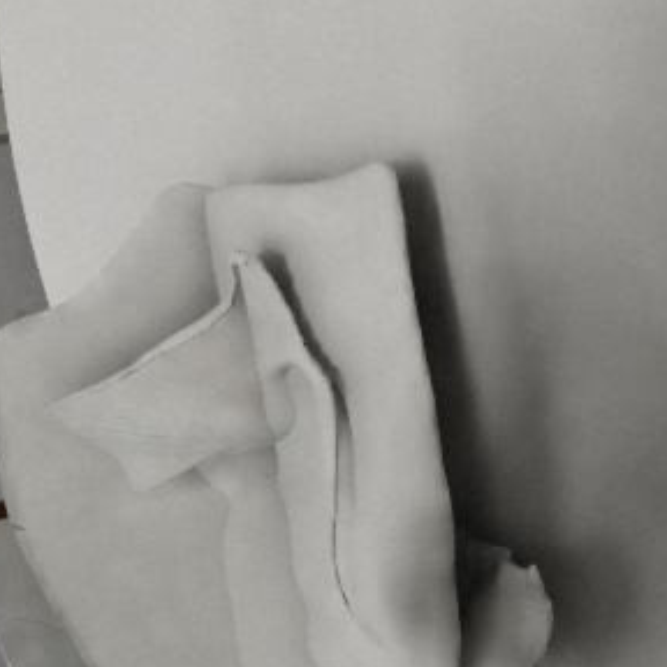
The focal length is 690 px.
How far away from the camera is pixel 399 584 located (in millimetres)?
129

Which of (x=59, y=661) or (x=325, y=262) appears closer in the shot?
(x=325, y=262)

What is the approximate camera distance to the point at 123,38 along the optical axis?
200mm

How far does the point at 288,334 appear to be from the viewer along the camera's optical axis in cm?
12.8

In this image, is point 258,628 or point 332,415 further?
point 258,628

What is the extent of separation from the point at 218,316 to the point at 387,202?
0.046m

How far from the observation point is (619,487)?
0.104m

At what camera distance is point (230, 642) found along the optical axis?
167mm

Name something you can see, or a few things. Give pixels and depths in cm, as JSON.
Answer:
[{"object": "white cloth", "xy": [288, 408], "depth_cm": 14.1}]

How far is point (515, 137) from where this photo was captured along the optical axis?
0.101 m

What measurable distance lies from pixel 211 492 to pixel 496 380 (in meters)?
0.070

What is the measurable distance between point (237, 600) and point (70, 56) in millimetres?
205

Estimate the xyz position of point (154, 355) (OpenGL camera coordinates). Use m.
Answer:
(-0.036, -0.005, -0.137)

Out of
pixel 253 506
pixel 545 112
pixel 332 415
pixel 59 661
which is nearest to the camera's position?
pixel 545 112

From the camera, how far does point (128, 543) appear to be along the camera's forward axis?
147mm

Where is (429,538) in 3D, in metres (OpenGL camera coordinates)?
(0.016, -0.037, -0.118)

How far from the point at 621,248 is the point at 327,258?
0.052 m

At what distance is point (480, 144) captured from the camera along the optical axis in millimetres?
107
